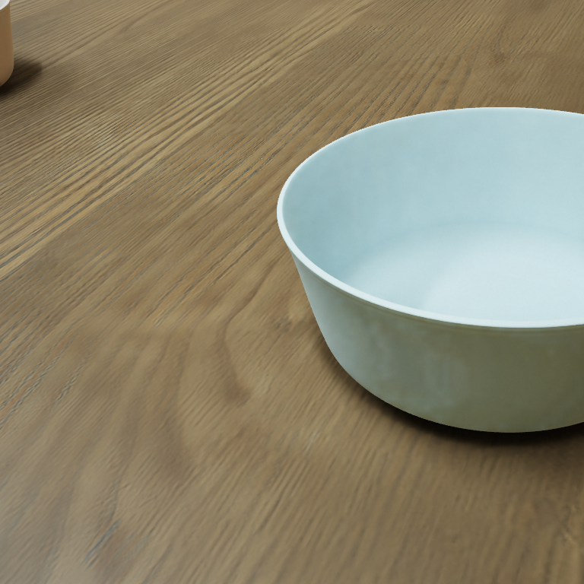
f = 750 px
Tell me how far into the scene the point at <33, 426> sits, measured from the camera. (Unit: cm) Number only. Answer: 21.3
Estimate the camera's range to the point at <166, 228>. (Unit: cm) Number only. Answer: 30.1
What depth would a depth sensor at the camera report for the point at <36, 173> in cm? Number only. Answer: 35.7
Quick one: the point at <220, 423> nearer the lens than the point at <545, 377>? Answer: No
Where along the depth axis is the point at <382, 152>, counting from the camera in cm? Number only. Answer: 24.6
